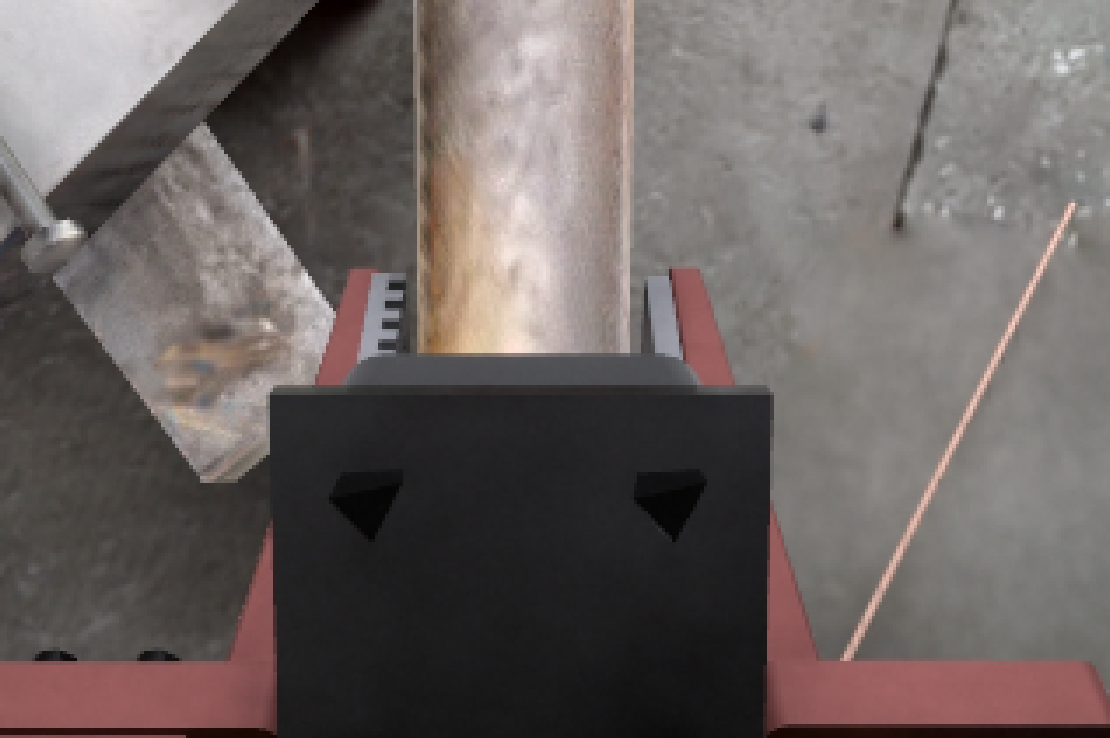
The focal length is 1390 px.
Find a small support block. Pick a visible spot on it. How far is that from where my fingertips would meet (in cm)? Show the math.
Where the fingertips would meet: pixel (525, 335), depth ≈ 17.3 cm
Small support block: pixel (243, 320), depth ≈ 26.6 cm
Ahead = object depth - fingertip depth = 26.6 - 17.3 = 9.3 cm
Right of the fingertips ≈ -5.4 cm
Down from the fingertips ≈ 0.3 cm
Straight-line distance = √(ahead² + right² + down²) = √(9.3² + (-5.4)² + 0.3²) = 10.8 cm
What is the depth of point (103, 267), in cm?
26.5
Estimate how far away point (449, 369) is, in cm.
8.7
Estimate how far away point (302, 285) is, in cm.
26.8
